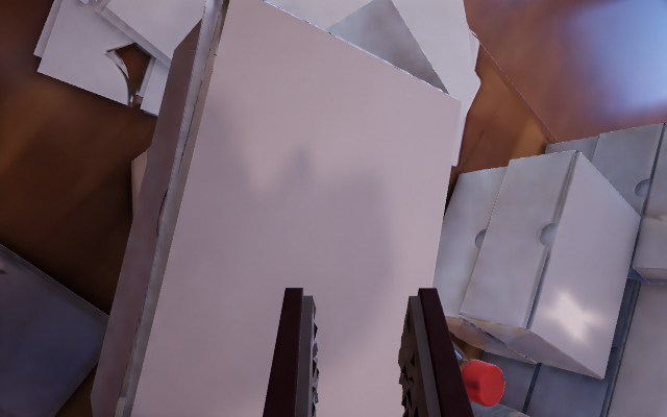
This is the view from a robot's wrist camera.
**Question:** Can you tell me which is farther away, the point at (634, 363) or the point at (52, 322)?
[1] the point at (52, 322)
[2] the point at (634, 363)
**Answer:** 2

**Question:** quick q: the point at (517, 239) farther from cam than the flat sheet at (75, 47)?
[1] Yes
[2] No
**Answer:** 1

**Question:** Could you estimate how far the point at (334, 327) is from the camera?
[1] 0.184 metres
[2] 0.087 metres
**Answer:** 1

